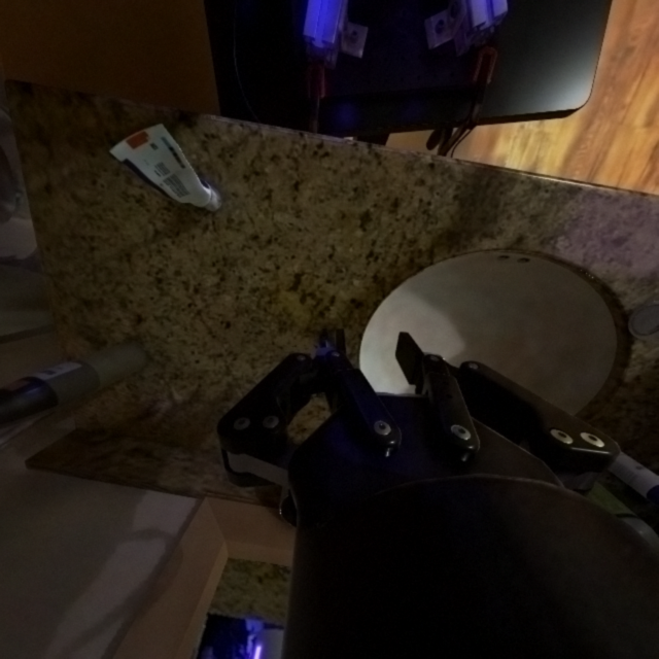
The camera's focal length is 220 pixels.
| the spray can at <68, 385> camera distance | 27.6 cm. |
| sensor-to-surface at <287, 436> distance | 8.2 cm. |
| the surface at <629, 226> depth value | 29.8 cm. |
